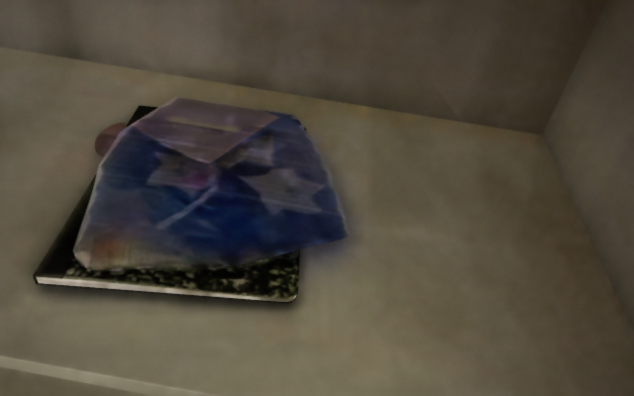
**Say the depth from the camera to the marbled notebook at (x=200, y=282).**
13.5 inches

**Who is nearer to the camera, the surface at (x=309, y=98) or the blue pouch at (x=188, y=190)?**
The blue pouch at (x=188, y=190)

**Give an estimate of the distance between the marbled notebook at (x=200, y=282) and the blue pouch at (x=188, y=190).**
3.6 inches

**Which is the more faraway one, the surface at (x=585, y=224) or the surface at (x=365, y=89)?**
The surface at (x=365, y=89)

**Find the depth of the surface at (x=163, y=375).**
11.7 inches

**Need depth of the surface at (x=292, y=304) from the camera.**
13.8 inches

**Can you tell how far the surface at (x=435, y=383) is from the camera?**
12.3 inches

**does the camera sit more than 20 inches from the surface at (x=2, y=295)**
No

